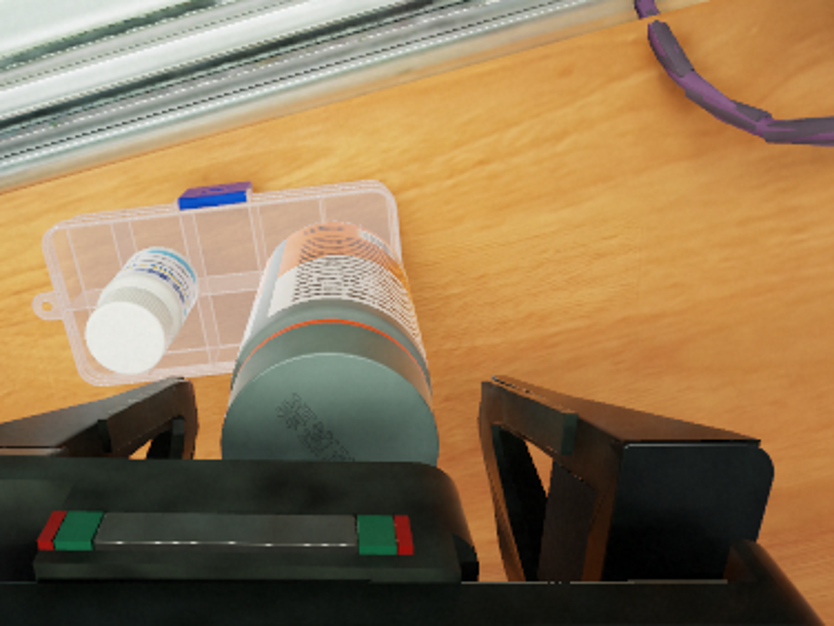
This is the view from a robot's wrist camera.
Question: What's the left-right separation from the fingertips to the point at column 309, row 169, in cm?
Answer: 1.0 centimetres to the left

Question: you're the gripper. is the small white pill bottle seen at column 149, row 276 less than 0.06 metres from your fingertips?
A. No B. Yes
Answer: A. No

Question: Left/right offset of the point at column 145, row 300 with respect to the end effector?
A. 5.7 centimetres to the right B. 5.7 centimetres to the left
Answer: B. 5.7 centimetres to the left

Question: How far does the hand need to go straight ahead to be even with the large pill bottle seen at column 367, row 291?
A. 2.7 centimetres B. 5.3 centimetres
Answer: A. 2.7 centimetres

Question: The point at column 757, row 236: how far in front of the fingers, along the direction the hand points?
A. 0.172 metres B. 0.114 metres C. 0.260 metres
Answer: B. 0.114 metres

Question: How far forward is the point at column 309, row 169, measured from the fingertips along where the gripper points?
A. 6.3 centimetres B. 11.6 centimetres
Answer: B. 11.6 centimetres

